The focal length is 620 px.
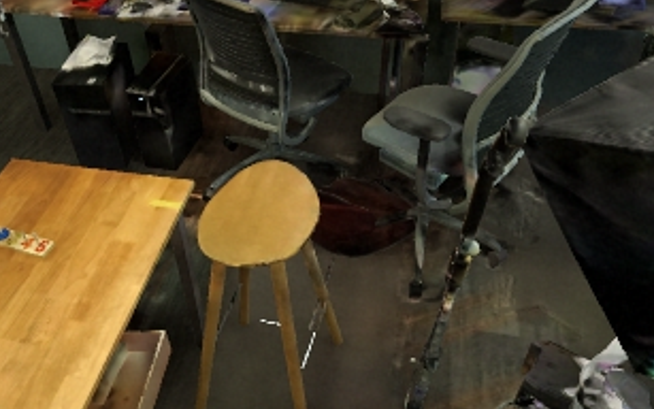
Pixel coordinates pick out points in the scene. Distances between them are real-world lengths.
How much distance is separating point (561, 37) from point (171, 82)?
1.678 m

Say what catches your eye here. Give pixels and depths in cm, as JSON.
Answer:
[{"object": "stool", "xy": [282, 211], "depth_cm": 170.0}, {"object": "office chair", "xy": [427, 141], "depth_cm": 212.1}, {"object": "wooden peg board", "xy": [35, 243], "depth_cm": 163.3}]

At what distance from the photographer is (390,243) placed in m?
2.644

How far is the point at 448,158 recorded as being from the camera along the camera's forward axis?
2265 mm

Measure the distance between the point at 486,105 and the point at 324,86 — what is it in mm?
864

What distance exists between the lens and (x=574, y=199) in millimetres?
880

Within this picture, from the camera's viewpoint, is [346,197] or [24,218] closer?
[24,218]

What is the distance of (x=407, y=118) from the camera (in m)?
2.104

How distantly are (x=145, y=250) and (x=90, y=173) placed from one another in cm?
39.1

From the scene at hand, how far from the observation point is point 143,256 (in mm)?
1620

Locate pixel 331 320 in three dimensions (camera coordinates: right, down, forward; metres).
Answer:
(0.013, 0.411, 2.209)

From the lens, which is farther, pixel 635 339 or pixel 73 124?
pixel 73 124

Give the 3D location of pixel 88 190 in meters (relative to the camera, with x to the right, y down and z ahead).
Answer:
(-0.702, -0.041, 1.806)

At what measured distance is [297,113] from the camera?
2.580 metres

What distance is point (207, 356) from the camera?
192.1 cm

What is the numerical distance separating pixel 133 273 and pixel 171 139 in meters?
1.476

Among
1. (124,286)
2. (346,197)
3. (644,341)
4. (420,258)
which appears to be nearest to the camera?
(644,341)

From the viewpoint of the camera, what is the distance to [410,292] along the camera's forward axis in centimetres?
243.9
